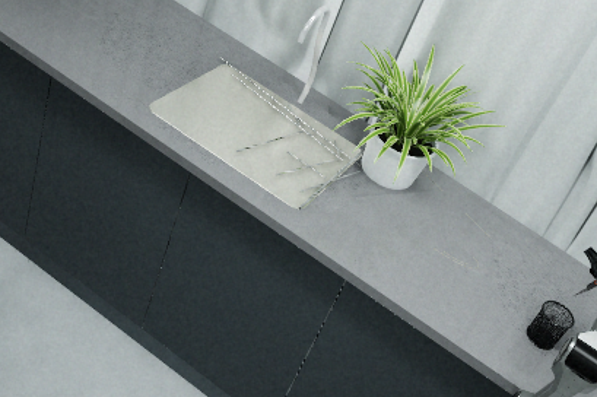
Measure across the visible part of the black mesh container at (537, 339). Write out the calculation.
True size: about 13.0 cm
Opposite edges: (531, 342), (565, 306)
Size in the image = sqrt((565 - 531)^2 + (342 - 306)^2) = 50 px
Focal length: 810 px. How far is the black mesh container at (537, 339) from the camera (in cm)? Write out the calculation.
Distance = focal length * true size / size in the image = 810 * 13.0 / 50 = 210.6 cm
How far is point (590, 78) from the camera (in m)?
2.30
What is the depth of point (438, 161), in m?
2.62
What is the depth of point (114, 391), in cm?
257.7
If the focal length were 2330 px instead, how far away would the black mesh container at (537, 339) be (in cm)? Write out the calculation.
Distance = focal length * true size / size in the image = 2330 * 13.0 / 50 = 605.8 cm
